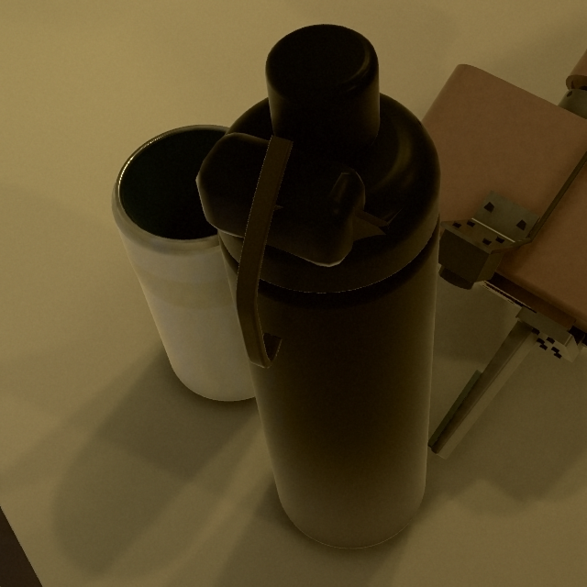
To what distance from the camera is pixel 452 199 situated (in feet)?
1.56

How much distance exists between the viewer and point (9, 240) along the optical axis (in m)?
0.60

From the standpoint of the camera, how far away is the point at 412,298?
0.32 metres

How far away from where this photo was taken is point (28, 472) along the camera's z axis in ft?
1.66

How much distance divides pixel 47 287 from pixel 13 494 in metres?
0.13

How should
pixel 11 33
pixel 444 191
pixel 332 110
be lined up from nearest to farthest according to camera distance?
pixel 332 110
pixel 444 191
pixel 11 33

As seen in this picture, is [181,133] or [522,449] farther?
[522,449]

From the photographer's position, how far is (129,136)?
0.64 m

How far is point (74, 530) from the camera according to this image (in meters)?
0.48

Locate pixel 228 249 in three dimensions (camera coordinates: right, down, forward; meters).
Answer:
(-0.020, -0.014, 0.306)

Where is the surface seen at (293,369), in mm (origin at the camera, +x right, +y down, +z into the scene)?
(0, 26, 336)

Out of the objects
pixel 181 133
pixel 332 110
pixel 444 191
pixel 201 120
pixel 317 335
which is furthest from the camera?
pixel 201 120

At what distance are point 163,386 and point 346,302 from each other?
0.819 ft

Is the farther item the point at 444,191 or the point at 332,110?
the point at 444,191

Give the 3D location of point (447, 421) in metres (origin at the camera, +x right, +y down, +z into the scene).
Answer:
(0.072, 0.060, 0.461)

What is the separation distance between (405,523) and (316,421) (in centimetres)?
12.6

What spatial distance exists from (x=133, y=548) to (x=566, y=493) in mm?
212

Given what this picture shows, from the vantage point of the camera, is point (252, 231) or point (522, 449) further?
point (522, 449)

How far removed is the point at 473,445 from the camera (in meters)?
0.49

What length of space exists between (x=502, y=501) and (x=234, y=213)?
0.26 metres

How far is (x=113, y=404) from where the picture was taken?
525mm

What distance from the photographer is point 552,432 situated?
0.49m

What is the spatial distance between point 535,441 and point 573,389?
37mm
